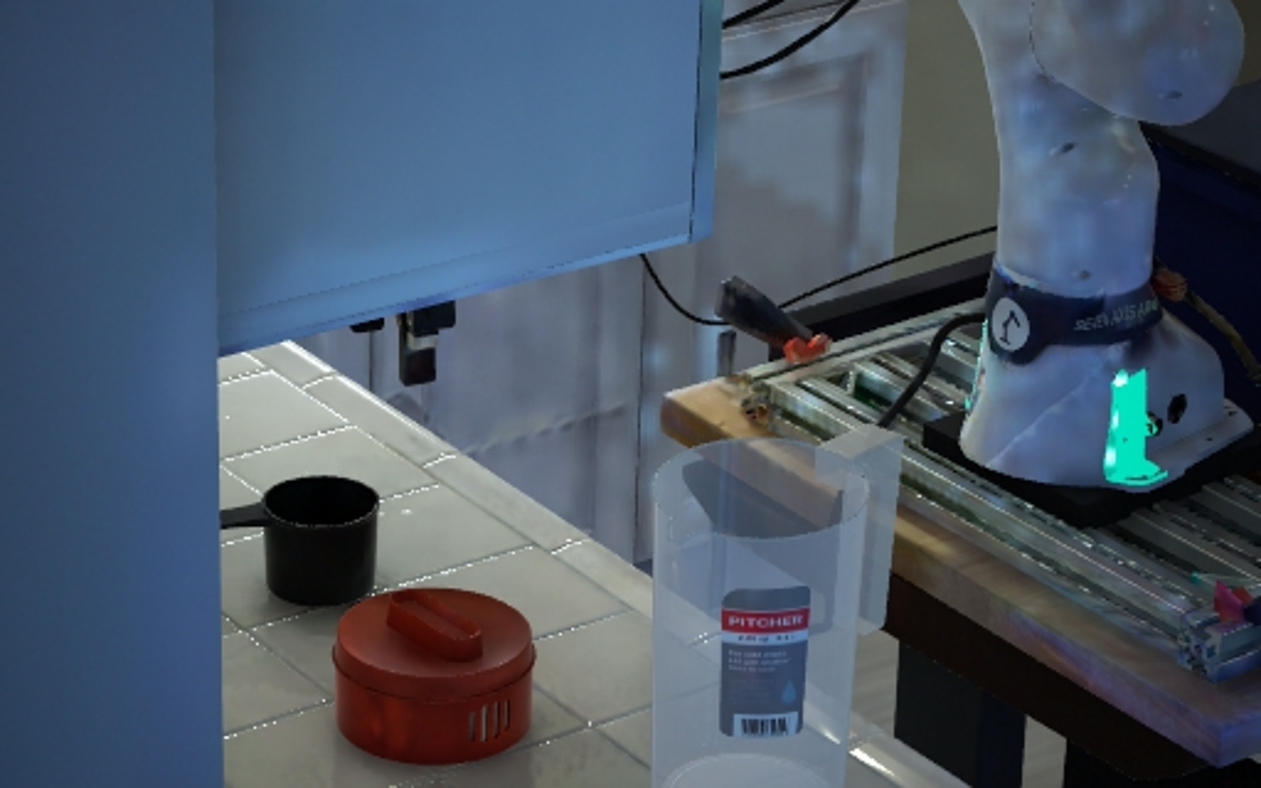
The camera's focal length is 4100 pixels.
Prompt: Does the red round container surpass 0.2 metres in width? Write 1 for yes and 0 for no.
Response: 0

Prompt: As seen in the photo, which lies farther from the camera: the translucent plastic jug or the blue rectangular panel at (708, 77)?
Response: Of the translucent plastic jug and the blue rectangular panel at (708, 77), the one with the larger depth is the translucent plastic jug.

